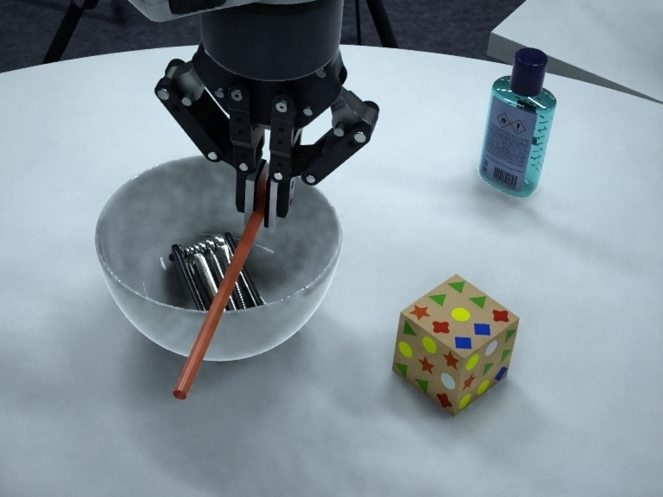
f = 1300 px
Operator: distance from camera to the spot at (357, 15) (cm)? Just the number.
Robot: 162.5
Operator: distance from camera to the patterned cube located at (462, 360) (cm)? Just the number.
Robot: 78.3
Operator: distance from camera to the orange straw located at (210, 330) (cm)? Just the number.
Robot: 70.1
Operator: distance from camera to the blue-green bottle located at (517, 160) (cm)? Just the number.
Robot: 95.7
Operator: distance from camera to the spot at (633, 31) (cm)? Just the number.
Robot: 116.7
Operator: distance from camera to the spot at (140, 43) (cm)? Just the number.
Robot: 239.6
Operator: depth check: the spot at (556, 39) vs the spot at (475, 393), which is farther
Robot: spot at (556, 39)
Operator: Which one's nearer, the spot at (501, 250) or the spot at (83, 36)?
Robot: spot at (501, 250)
